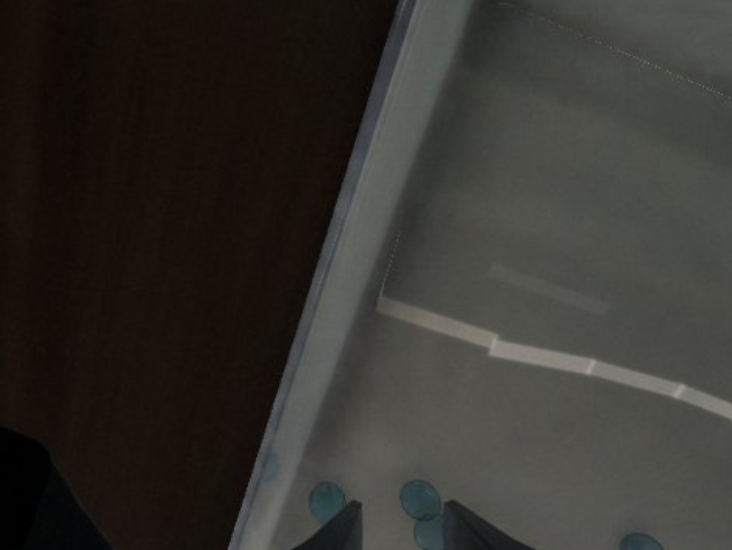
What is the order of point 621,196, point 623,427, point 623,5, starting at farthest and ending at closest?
1. point 623,427
2. point 621,196
3. point 623,5

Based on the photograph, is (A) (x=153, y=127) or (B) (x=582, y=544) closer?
(A) (x=153, y=127)

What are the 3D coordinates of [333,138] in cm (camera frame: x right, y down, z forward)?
(-0.6, -2.7, 9.3)

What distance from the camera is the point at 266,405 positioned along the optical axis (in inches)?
4.83

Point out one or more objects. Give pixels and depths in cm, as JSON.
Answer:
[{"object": "blue clear bead", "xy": [425, 497], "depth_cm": 12.0}]

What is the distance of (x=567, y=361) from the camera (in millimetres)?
109

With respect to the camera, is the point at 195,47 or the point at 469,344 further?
the point at 469,344

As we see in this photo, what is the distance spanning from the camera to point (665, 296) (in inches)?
3.96

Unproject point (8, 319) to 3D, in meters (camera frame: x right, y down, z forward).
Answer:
(-0.084, 0.010, 0.116)

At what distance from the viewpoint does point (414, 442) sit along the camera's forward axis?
122 mm

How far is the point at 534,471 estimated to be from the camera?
4.89 inches

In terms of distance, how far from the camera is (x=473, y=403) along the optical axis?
0.380ft

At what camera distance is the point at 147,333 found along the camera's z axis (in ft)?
0.378

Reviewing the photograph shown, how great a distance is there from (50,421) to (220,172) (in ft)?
0.281

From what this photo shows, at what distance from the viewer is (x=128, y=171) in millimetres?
98

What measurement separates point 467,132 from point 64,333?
0.104 metres

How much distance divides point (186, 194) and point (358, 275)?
42mm

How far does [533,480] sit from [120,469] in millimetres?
113
